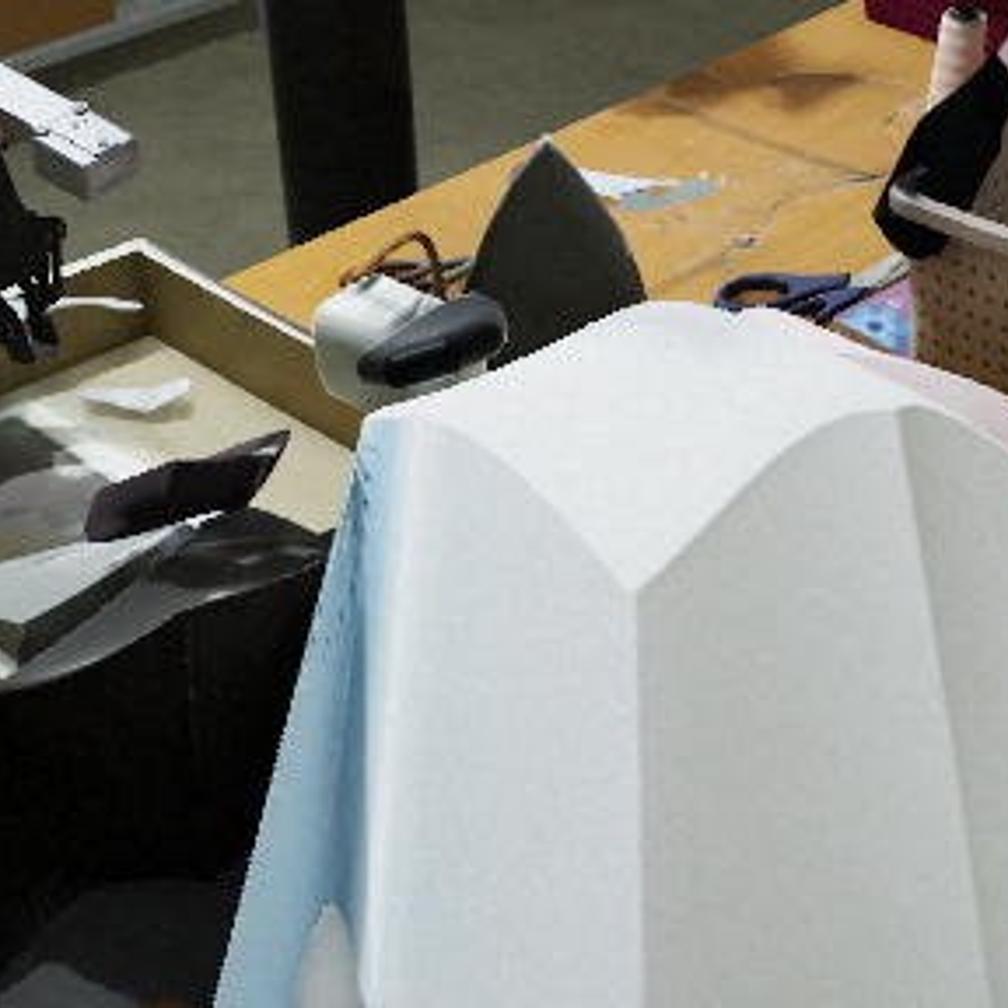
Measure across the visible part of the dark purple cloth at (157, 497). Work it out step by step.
Real size ≈ 10.1 cm
Opposite edges: (87, 517), (275, 466)
Size in the image = √((275 − 87)² + (517 − 466)²) = 195 px
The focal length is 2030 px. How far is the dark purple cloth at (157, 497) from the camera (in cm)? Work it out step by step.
Distance = focal length × real size ÷ size in the image = 2030 × 10.1 ÷ 195 = 105.1 cm
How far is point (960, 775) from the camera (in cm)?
85.3
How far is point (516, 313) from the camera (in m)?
1.275
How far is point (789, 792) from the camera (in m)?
0.801
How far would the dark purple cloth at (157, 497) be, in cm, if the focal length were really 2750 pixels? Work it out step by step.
Distance = focal length × real size ÷ size in the image = 2750 × 10.1 ÷ 195 = 142.4 cm
